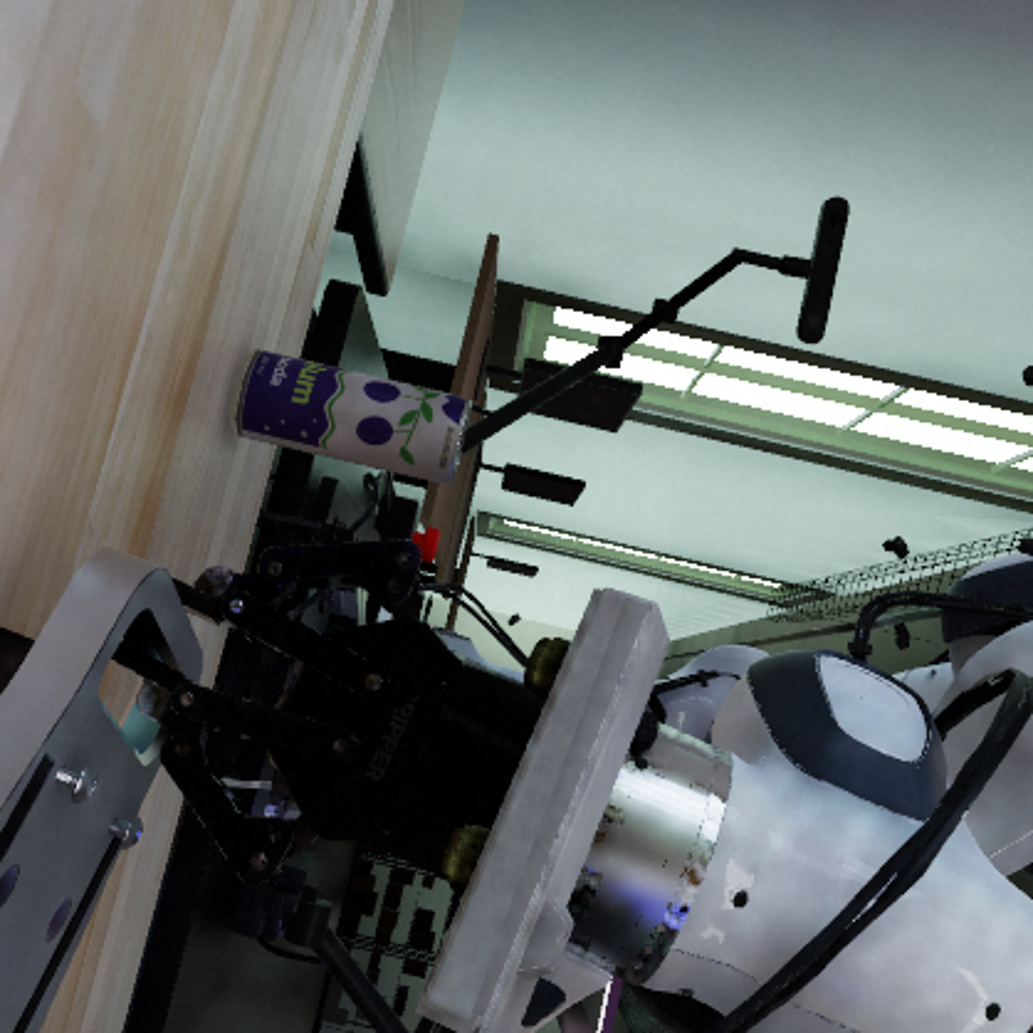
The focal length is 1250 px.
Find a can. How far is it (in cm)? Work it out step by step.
Location: (426, 428)
Edge pixels: (232, 389), (461, 442)
Span in pixels = √((461 - 232)² + (442 - 389)²) = 235 px
Actual span ≈ 13.5 cm
Depth = focal length · actual span / span in pixels = 1250 · 13.5 / 235 = 71.8 cm
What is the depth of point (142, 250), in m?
0.51
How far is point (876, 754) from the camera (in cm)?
45.8
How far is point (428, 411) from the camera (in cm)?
71.8
